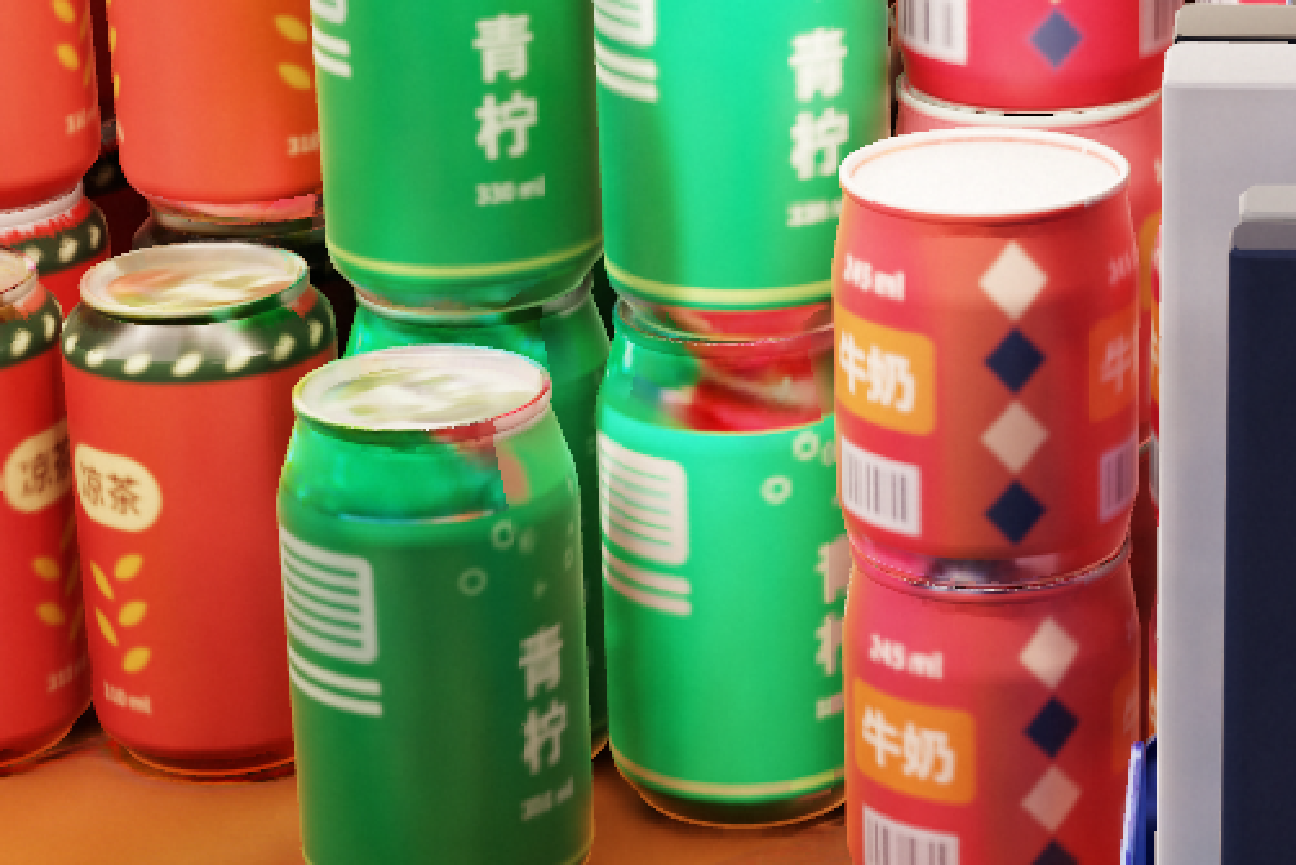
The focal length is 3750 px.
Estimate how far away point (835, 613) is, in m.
0.865
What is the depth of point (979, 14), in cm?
83.1
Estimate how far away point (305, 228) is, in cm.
94.2
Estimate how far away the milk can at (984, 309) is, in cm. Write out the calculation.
Real size ~ 10.4 cm
Opposite edges: (984, 127), (984, 586)
Apparent size = 586 - 127 = 459 px
Depth = focal length * real size / apparent size = 3750 * 10.4 / 459 = 85.0 cm
